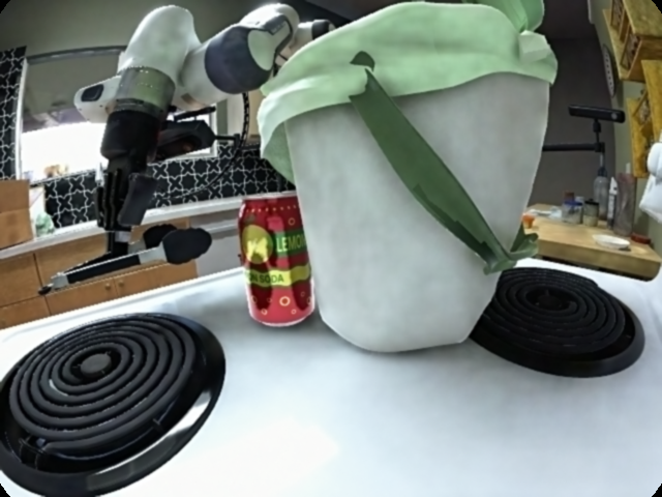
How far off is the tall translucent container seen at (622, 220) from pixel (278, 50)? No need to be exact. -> roughly 100 centimeters
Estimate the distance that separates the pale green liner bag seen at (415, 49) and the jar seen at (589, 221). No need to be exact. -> roughly 101 centimeters
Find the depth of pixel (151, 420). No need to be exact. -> roughly 12 centimeters
